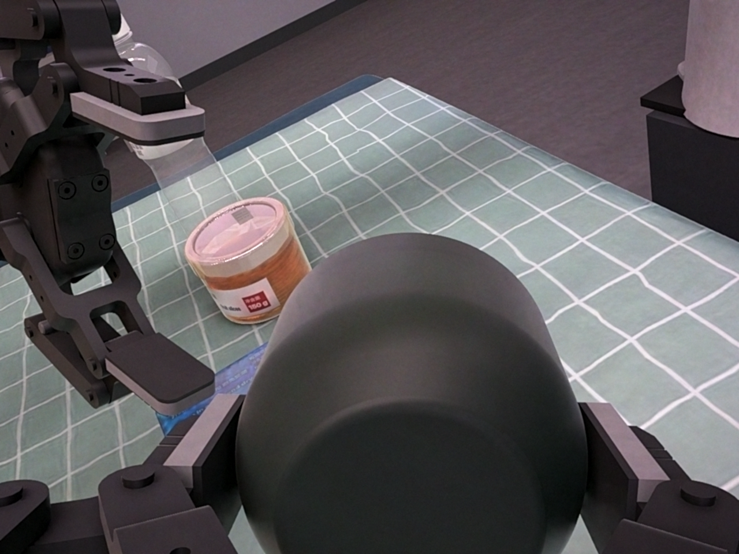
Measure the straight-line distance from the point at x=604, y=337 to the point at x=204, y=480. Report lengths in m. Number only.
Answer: 0.325
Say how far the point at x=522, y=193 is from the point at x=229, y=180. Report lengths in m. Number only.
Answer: 0.343
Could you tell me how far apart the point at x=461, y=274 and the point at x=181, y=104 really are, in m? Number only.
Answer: 0.097
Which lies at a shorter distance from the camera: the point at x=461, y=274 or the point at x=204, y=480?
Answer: point at x=204, y=480
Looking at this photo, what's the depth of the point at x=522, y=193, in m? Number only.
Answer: 0.533
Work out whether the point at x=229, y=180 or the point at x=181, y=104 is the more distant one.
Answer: point at x=229, y=180
